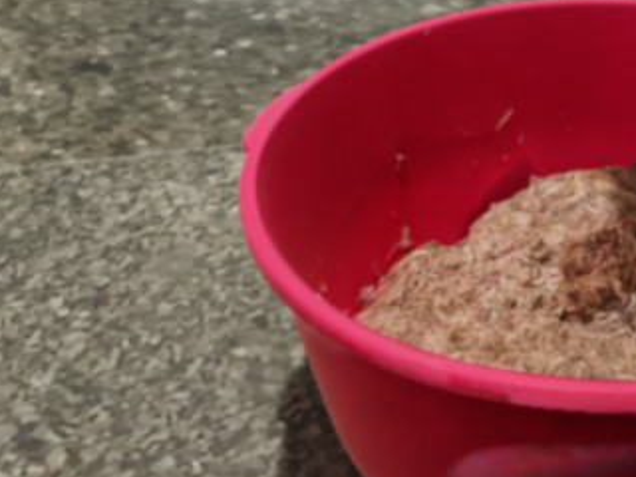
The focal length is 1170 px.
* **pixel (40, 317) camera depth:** 68.5 cm.
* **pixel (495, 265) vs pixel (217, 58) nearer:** Pixel (495, 265).
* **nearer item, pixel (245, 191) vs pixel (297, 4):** Pixel (245, 191).
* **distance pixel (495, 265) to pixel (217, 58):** 44.9 cm.
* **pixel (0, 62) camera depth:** 97.0 cm.
